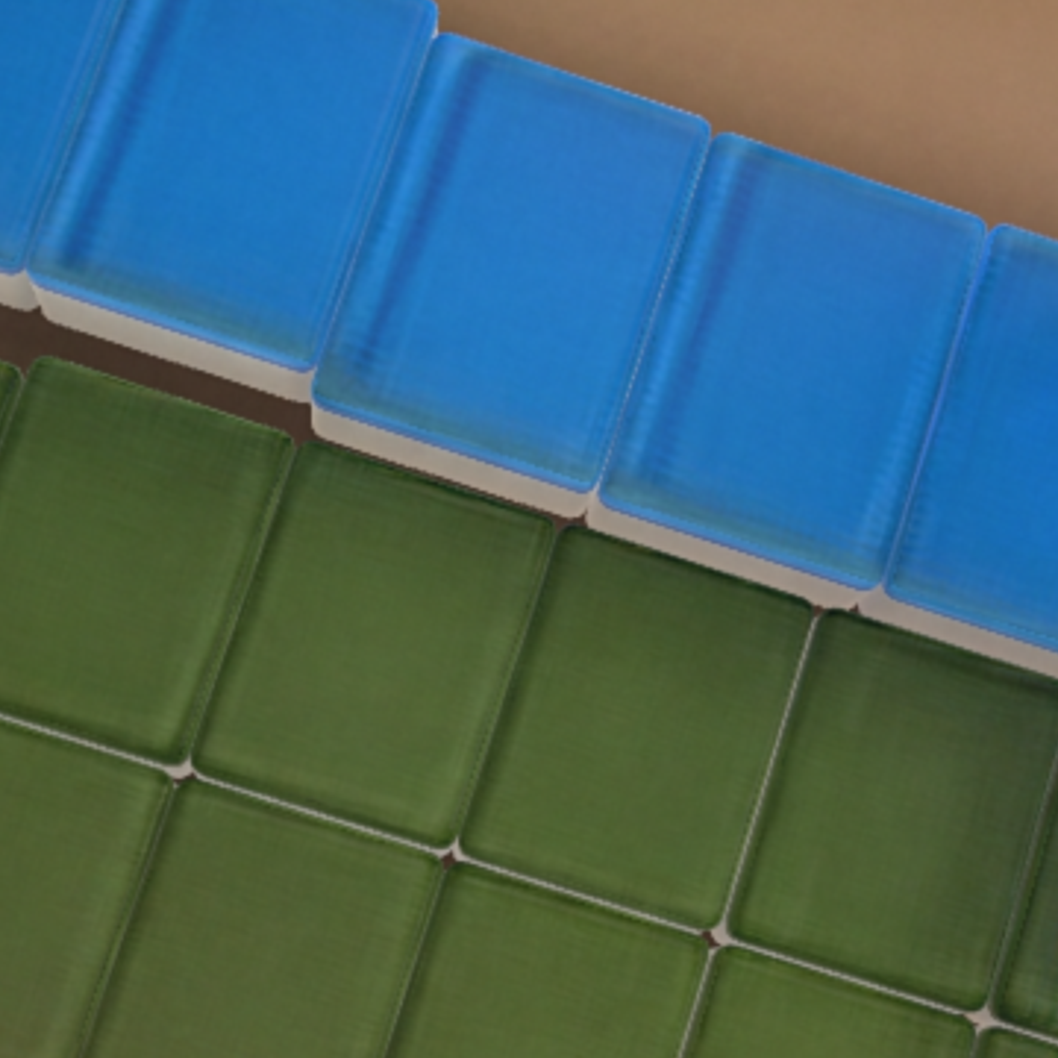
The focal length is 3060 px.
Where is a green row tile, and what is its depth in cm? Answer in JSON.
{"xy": [301, 941], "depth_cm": 30.8}
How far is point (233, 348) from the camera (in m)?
0.32
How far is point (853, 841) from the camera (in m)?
0.32
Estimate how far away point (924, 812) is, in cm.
32.0
